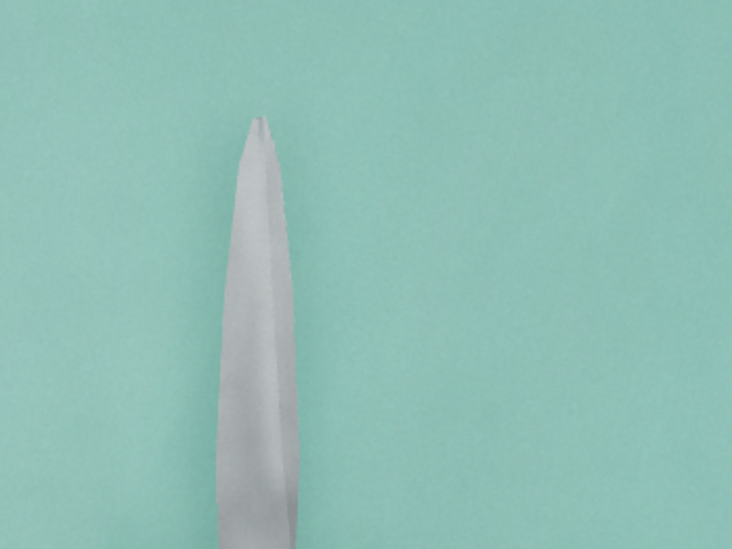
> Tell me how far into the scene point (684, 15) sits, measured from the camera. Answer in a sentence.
It's about 14.2 centimeters away.
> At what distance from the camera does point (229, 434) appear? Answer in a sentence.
Its depth is about 14.3 centimeters.
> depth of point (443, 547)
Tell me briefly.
Roughly 15.5 centimeters from the viewpoint.
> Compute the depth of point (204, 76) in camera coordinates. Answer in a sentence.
The camera is 13.8 centimeters from point (204, 76).
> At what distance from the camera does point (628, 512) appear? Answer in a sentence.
Point (628, 512) sits about 15.6 centimeters away.
